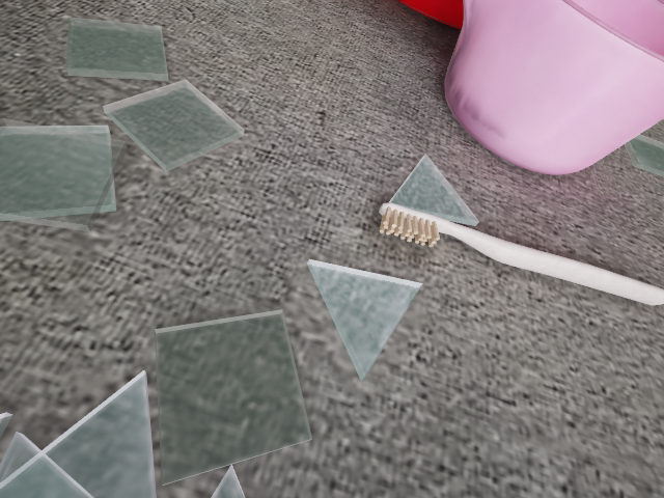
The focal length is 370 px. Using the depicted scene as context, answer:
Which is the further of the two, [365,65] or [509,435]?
[365,65]

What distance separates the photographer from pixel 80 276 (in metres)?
0.144

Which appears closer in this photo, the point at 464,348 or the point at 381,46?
the point at 464,348

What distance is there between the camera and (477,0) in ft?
0.742

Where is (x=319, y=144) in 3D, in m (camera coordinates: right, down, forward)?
(-0.008, -0.063, 0.223)

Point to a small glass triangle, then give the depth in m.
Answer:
(122,447), 0.114 m

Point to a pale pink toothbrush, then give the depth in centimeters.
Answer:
(518, 256), 19.9 centimeters

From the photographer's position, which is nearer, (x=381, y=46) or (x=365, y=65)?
(x=365, y=65)

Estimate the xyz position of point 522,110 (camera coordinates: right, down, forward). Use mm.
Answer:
(119, -87, 230)

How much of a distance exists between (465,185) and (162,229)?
0.182m

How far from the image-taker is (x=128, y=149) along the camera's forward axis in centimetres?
18.3

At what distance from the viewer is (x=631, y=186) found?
295mm

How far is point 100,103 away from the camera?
0.195 meters

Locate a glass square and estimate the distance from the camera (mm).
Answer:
[67, 180], 154 mm

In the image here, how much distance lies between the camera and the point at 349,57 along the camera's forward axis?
0.943ft

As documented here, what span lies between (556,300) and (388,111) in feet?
0.534

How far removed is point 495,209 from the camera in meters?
0.234

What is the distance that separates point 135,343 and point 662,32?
0.394m

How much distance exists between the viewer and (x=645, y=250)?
0.253 m

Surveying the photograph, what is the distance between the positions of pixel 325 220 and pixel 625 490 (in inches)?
6.97
